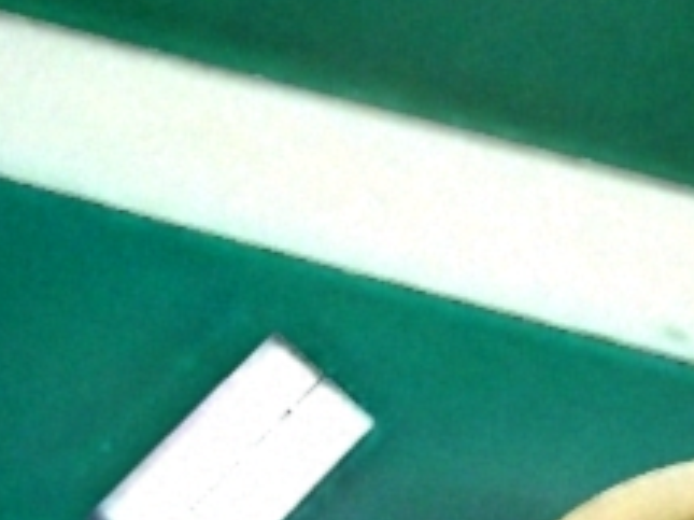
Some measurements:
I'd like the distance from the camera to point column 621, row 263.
21.8 cm.

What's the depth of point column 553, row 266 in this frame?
22.0 cm.

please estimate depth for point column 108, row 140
25.4 cm.

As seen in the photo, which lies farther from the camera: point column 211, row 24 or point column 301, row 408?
Point column 211, row 24.

